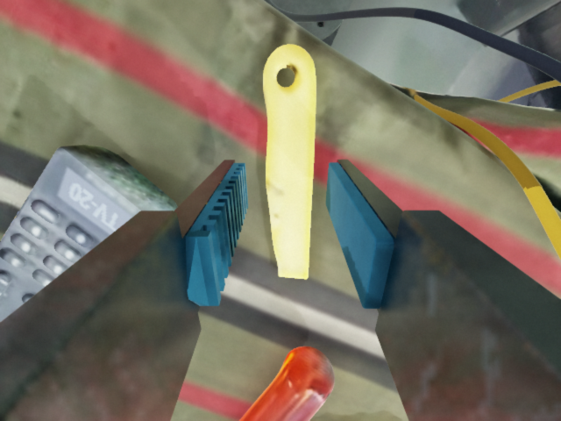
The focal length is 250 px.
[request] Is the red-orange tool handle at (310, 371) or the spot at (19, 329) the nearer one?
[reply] spot at (19, 329)
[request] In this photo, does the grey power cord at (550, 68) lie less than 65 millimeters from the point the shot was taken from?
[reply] no
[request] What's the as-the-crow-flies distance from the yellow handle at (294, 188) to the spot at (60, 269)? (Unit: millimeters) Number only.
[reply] 92
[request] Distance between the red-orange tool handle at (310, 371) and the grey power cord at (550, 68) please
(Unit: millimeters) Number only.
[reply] 200
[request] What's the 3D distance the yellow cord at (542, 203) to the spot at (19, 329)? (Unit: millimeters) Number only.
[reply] 121
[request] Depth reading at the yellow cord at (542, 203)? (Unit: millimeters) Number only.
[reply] 80
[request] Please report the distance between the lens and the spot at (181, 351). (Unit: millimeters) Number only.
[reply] 41
